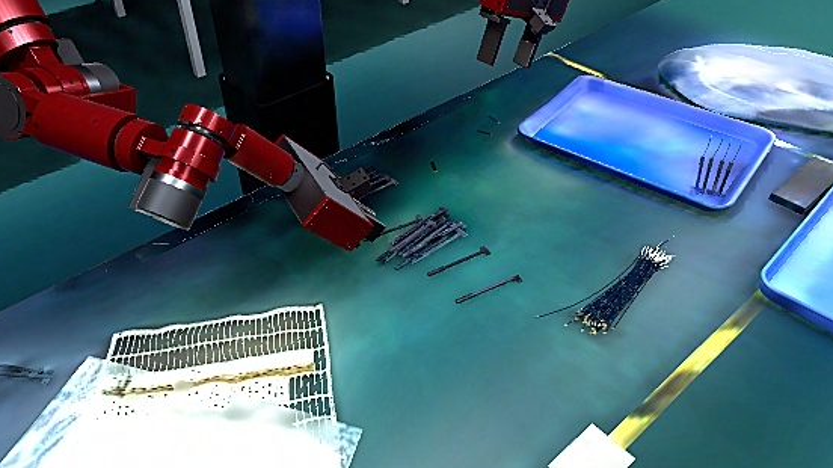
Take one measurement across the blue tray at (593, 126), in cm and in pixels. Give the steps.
Physical span ~ 34.0 cm
Opposite edges: (537, 108), (753, 175)
Apparent span = sqrt((753 - 537)**2 + (175 - 108)**2) = 226 px
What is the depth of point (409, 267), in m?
0.84
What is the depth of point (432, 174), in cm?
100.1
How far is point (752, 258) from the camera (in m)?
0.84
